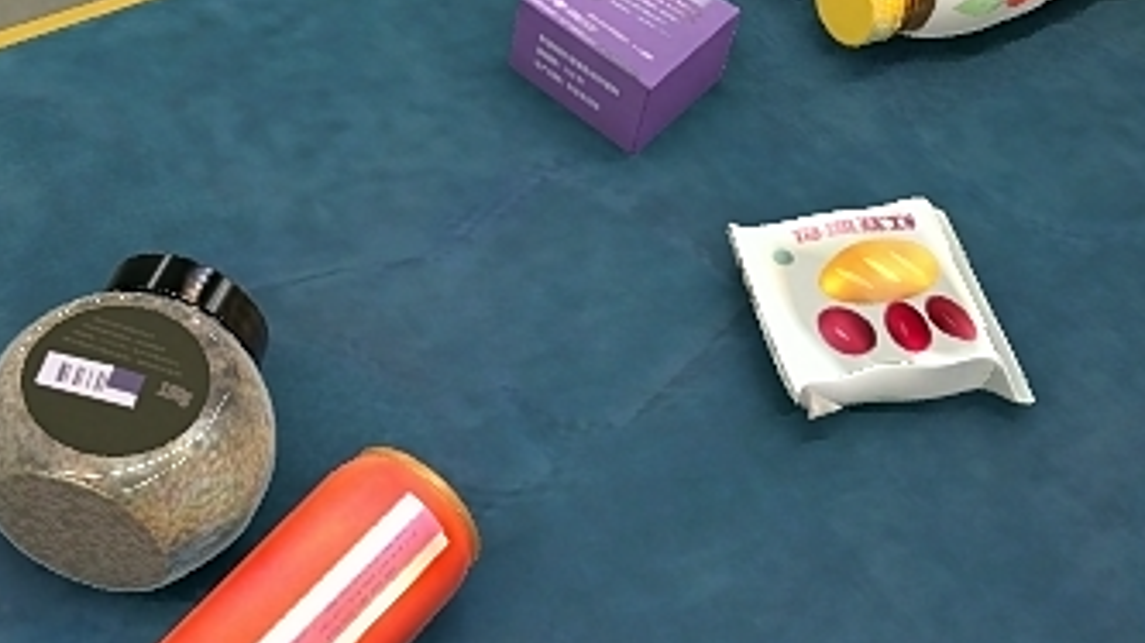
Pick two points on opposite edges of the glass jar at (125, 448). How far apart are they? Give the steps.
Actual size ≈ 9.7 cm
Edges: (125, 293), (125, 590)
Size in pixels = 590 - 293 = 297 px
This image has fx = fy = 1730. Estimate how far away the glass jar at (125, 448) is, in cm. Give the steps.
Depth = focal length * actual size / size in pixels = 1730 * 9.7 / 297 = 56.5 cm
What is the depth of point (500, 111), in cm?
72.6
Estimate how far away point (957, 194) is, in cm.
72.0
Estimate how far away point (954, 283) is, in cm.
65.3
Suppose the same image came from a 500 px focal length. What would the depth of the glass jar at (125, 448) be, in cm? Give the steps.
Depth = focal length * actual size / size in pixels = 500 * 9.7 / 297 = 16.3 cm
